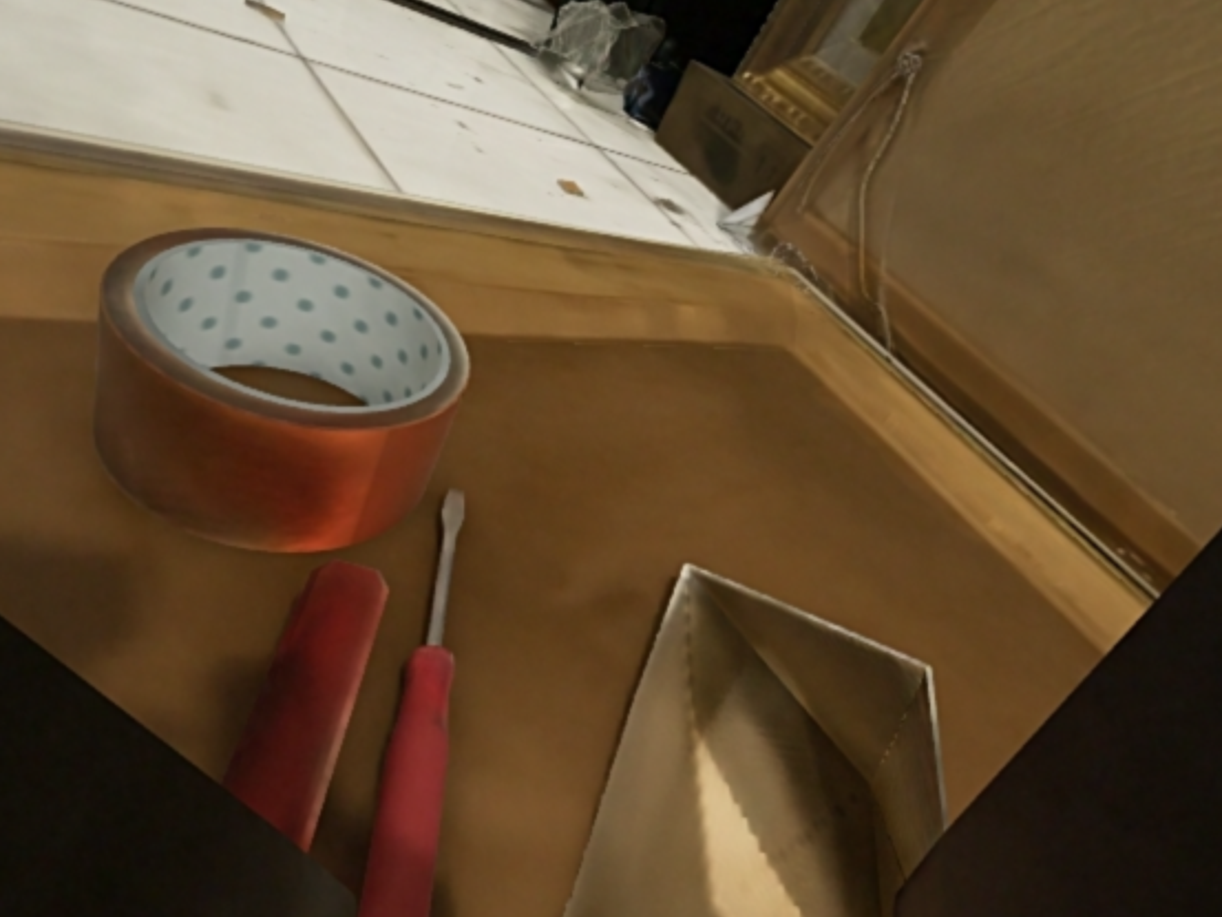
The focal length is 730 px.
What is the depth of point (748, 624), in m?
0.266
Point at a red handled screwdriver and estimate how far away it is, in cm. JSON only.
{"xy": [403, 876], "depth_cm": 15.9}
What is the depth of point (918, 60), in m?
0.685
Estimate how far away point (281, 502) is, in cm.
20.8
